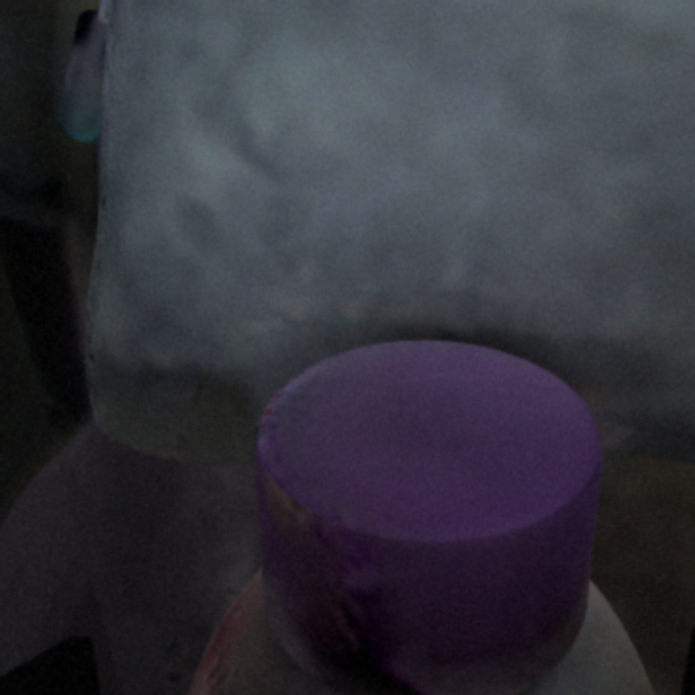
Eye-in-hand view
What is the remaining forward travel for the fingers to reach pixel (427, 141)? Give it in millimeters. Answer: 26
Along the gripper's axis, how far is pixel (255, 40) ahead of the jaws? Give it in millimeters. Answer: 34
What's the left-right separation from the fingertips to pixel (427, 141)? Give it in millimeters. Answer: right: 5
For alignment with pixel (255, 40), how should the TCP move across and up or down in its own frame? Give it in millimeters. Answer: left: 21, up: 88
